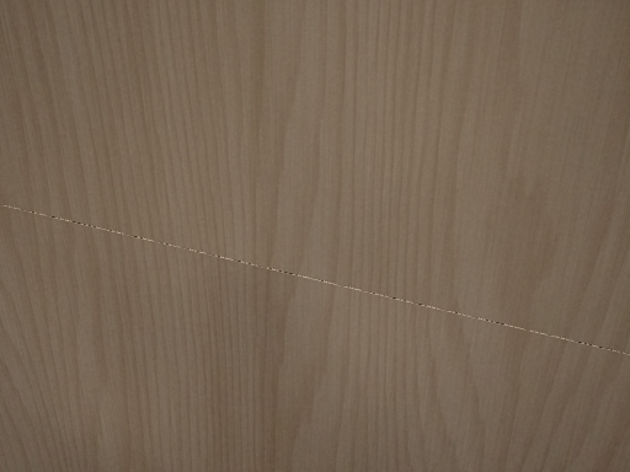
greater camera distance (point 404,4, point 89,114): point 89,114
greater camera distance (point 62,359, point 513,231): point 62,359
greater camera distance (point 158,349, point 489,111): point 158,349
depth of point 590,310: 0.409 m
